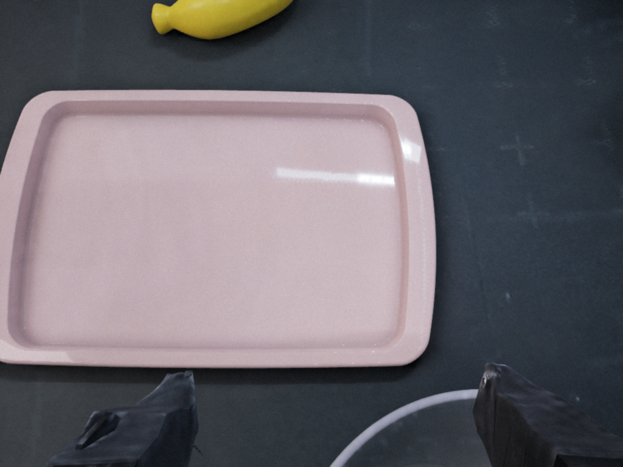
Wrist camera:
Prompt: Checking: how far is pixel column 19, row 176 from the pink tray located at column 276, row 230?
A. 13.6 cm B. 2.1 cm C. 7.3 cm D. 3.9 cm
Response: A

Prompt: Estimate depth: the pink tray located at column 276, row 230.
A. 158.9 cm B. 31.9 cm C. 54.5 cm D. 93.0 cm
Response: B

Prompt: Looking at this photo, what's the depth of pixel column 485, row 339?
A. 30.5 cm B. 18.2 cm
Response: A

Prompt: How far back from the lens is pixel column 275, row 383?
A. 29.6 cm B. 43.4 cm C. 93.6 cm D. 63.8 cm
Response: A

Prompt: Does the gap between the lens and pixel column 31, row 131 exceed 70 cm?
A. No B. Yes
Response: A

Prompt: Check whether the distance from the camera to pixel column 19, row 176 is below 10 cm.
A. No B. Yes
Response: A

